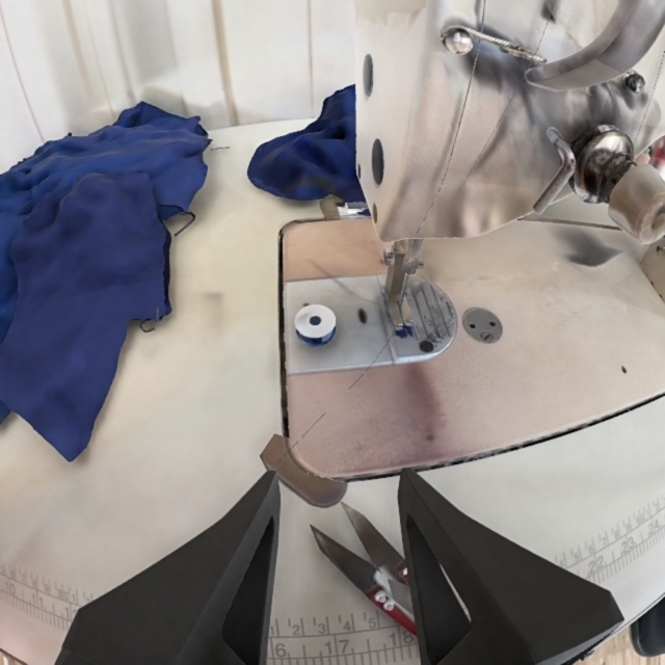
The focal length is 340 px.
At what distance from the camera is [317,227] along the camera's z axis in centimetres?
23.1

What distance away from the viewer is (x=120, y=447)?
0.448 ft

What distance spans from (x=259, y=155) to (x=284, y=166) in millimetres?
76

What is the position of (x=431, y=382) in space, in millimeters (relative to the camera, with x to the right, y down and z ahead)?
(49, 25, 161)

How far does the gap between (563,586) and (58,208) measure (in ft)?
1.039

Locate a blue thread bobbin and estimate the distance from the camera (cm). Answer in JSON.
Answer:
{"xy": [314, 320], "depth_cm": 17.5}

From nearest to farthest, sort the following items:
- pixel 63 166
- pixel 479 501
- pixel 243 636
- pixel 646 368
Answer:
pixel 243 636 → pixel 479 501 → pixel 646 368 → pixel 63 166

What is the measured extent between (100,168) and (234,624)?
0.320 metres

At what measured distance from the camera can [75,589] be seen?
3.58 inches

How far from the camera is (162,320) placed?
18.2 centimetres

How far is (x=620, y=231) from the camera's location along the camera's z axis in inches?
10.02

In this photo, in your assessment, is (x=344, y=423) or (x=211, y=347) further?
(x=211, y=347)

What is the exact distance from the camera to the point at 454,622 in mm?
63

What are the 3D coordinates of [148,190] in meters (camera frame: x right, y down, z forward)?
(-0.144, -0.110, 0.217)

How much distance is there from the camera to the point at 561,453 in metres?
0.133

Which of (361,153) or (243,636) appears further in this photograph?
(361,153)

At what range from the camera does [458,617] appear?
6.4 cm

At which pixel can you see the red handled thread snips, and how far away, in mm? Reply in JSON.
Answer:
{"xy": [360, 566], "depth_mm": 108}

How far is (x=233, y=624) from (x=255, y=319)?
5.80 inches
